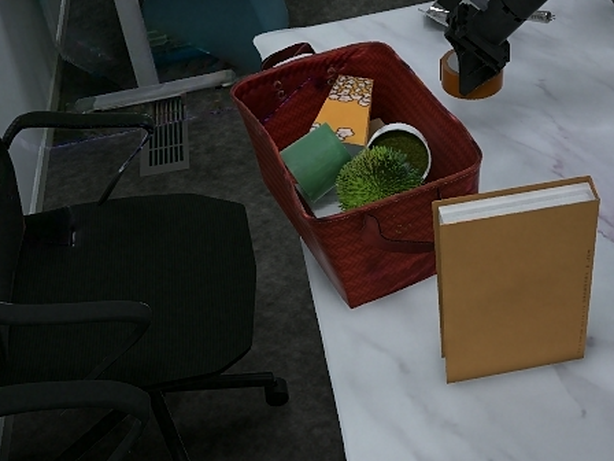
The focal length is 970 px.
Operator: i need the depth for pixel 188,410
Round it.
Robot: About 211 centimetres
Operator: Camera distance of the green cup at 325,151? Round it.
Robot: About 129 centimetres
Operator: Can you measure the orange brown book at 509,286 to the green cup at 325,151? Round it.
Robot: About 33 centimetres
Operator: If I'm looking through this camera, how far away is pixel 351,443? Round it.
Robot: About 114 centimetres
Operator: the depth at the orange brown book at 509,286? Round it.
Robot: About 109 centimetres
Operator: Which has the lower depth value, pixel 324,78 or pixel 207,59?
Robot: Pixel 324,78
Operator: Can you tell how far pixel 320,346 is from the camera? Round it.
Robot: About 220 centimetres
